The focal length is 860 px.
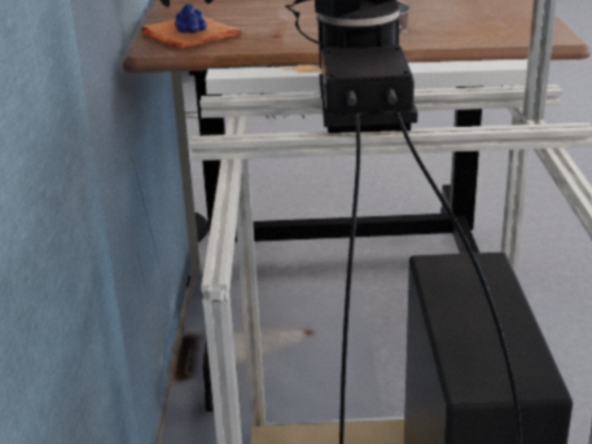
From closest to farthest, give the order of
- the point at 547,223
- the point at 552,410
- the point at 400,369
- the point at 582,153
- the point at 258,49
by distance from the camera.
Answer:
the point at 552,410, the point at 258,49, the point at 400,369, the point at 547,223, the point at 582,153

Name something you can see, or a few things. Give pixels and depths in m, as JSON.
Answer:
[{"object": "blue grapes", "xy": [185, 17], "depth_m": 1.230}, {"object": "folded cloth", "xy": [161, 30], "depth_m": 1.247}]

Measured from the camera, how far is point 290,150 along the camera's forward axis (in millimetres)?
899

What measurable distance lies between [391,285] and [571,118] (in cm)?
107.1

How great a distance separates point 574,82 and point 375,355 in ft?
5.276

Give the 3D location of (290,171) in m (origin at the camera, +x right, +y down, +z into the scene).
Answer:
(-0.014, -0.134, 2.294)

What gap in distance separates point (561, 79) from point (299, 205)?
3.977 ft

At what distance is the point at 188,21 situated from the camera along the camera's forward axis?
1229 mm

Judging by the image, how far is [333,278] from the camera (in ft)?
6.008

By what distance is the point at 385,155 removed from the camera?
2360 mm

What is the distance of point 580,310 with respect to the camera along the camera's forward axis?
170.0 centimetres

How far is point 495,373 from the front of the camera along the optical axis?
2.763ft

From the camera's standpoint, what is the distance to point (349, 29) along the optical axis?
94.7cm

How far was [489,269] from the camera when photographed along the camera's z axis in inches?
39.74

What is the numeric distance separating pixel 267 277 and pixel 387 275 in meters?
0.256

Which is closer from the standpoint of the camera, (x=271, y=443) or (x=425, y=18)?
(x=271, y=443)

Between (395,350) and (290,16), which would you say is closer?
(290,16)

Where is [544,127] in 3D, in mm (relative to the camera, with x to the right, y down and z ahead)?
(262, -100, 899)
